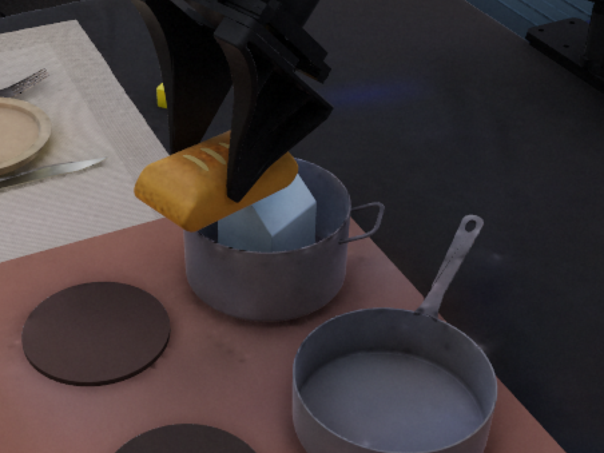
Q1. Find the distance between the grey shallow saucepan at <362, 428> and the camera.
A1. 25.2 inches

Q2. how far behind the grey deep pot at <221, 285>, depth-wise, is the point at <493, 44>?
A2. 17.3 inches

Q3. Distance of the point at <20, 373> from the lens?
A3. 26.5 inches

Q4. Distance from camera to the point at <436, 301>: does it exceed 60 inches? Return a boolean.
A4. false

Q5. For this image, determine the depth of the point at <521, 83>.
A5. 42.3 inches

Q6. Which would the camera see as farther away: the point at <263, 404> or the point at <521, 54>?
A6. the point at <521, 54>

